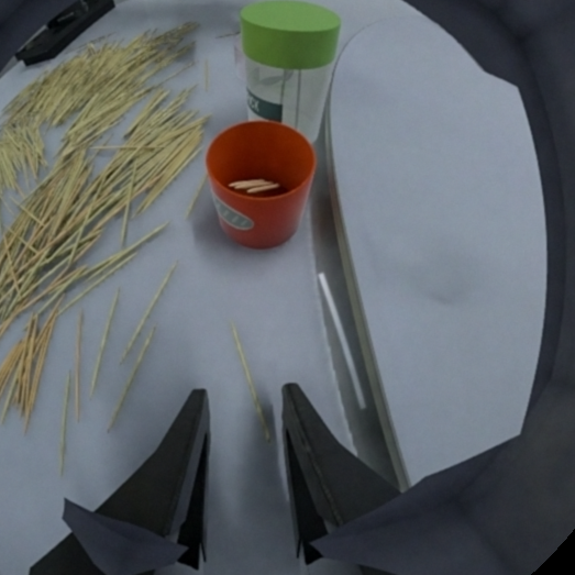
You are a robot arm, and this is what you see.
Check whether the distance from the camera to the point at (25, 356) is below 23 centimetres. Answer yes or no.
yes
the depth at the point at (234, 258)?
14.6 centimetres
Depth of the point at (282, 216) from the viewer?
11.8 centimetres
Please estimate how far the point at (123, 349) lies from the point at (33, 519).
12.6 centimetres
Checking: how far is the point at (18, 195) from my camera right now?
14.4 centimetres
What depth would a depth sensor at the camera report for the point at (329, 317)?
14.1 centimetres
